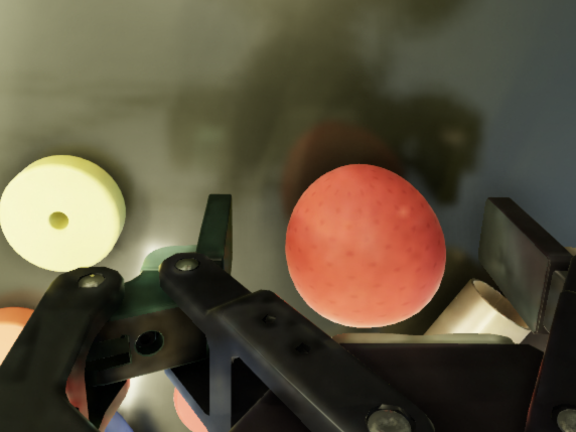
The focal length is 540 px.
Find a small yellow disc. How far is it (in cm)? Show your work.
Location: (41, 218)
Opposite edges: (21, 171), (105, 256)
Size in pixels = sqrt((105 - 21)**2 + (256 - 171)**2) = 120 px
Actual size ~ 3.7 cm
Distance = focal length * actual size / size in pixels = 540 * 3.7 / 120 = 16.6 cm
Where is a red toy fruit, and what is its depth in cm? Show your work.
Location: (386, 229)
Opposite edges: (365, 164), (365, 327)
Size in pixels = 327 - 164 = 163 px
Actual size ~ 4.4 cm
Distance = focal length * actual size / size in pixels = 540 * 4.4 / 163 = 14.6 cm
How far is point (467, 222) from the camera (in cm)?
18.6
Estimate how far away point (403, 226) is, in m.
0.143
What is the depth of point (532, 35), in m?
0.168
